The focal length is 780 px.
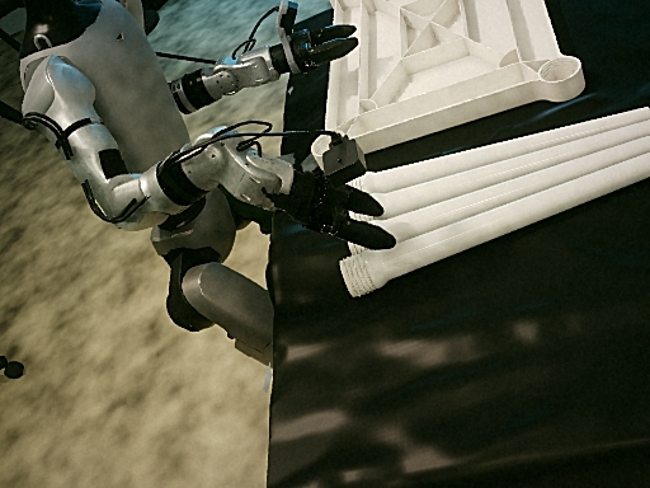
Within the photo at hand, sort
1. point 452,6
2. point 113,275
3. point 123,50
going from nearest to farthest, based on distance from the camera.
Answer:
point 123,50 < point 452,6 < point 113,275

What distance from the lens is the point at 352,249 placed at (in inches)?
39.80

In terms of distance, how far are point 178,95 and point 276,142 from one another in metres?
1.459

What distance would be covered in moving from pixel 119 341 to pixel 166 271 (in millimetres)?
278

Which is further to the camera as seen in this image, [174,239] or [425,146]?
[174,239]

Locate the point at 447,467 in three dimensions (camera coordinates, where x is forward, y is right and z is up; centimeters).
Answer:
(77.5, 12.2, -22.2)

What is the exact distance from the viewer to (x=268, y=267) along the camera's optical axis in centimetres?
108.7

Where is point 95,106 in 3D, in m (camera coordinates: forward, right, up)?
(1.060, -0.312, 0.188)

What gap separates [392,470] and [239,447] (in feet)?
3.805

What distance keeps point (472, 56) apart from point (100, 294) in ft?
5.595

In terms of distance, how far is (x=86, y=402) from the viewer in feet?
7.347

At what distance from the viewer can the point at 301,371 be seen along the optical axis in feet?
3.126

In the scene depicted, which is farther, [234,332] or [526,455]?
[234,332]

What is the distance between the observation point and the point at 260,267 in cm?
233.2

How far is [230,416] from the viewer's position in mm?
1977

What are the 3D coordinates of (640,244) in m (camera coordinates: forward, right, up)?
(0.878, 0.356, -0.001)

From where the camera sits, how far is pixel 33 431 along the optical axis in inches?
88.50

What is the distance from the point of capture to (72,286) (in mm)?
2679

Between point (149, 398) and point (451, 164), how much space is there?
138.0 cm

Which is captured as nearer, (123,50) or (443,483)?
(443,483)

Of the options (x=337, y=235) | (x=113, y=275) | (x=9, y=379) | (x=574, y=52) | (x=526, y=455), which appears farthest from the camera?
(x=113, y=275)

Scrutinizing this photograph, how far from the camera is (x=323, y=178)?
91.8cm

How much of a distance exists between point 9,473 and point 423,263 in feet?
5.509
